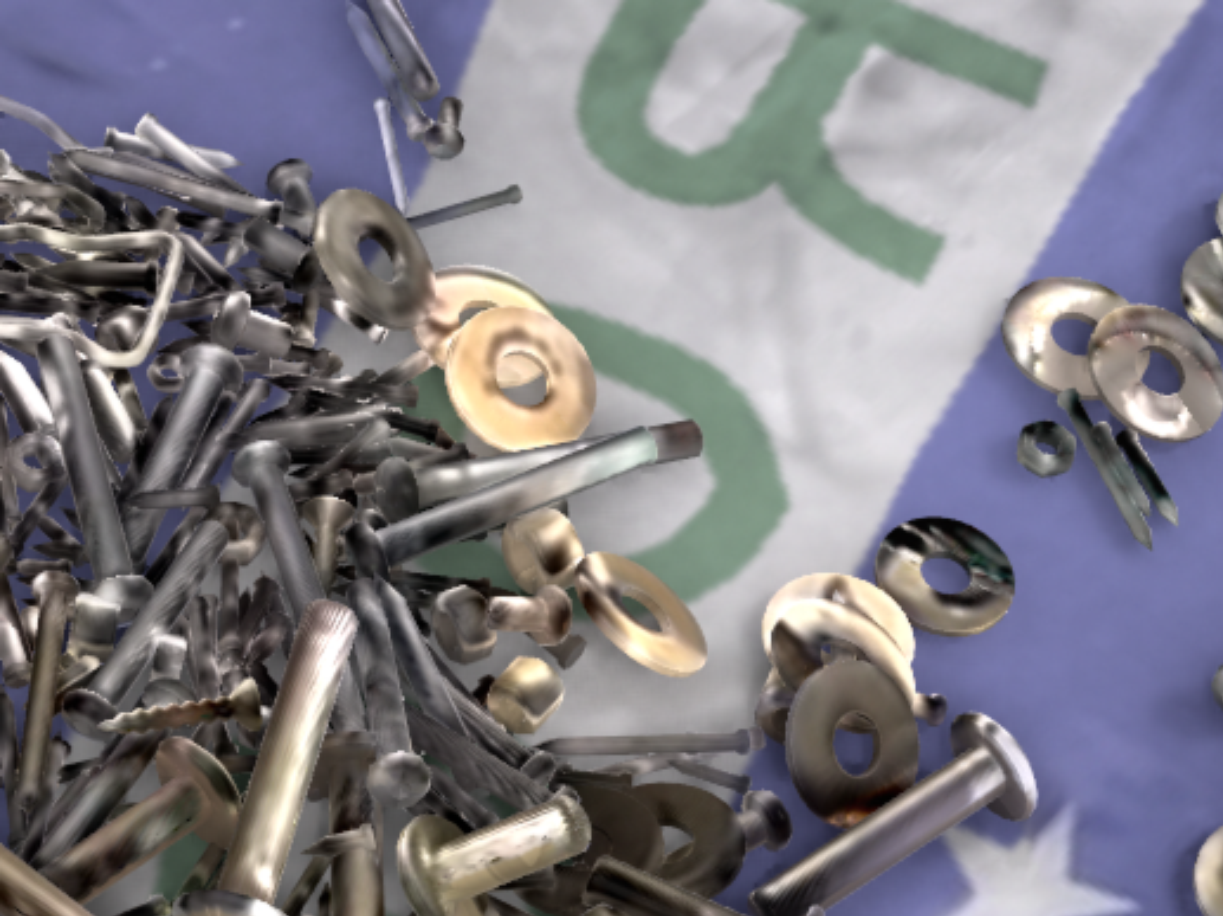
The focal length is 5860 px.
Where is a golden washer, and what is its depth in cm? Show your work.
Location: (599, 600)
Edges: (584, 557), (697, 670)
Span in pixels = sqrt((697 - 584)^2 + (670 - 557)^2) = 160 px
Real span: about 1.6 cm
Distance from the camera = focal length * real span / span in pixels = 5860 * 1.6 / 160 = 58.6 cm
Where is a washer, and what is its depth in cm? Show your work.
Location: (919, 597)
Edges: (896, 526), (994, 624)
Span in pixels = sqrt((994 - 896)^2 + (624 - 526)^2) = 139 px
Real span: about 1.5 cm
Distance from the camera = focal length * real span / span in pixels = 5860 * 1.5 / 139 = 63.2 cm
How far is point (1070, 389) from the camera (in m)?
0.629
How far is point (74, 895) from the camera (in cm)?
55.8
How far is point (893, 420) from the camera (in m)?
0.625
